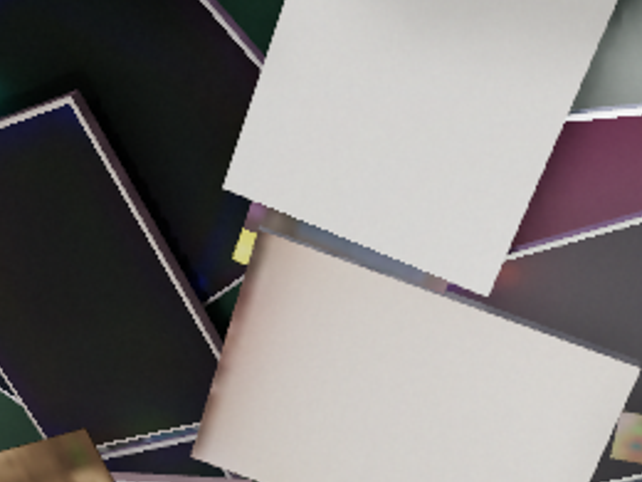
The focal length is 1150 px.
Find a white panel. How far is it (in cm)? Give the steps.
Location: (366, 60)
Endpoints: (281, 14), (562, 127)
Apparent span = sqrt((562 - 281)^2 + (127 - 14)^2) = 303 px
Actual span ≈ 4.4 cm
Depth = focal length * actual span / apparent span = 1150 * 4.4 / 303 = 16.7 cm
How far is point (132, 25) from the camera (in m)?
0.18
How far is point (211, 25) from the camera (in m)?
0.17
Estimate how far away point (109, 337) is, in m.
0.20
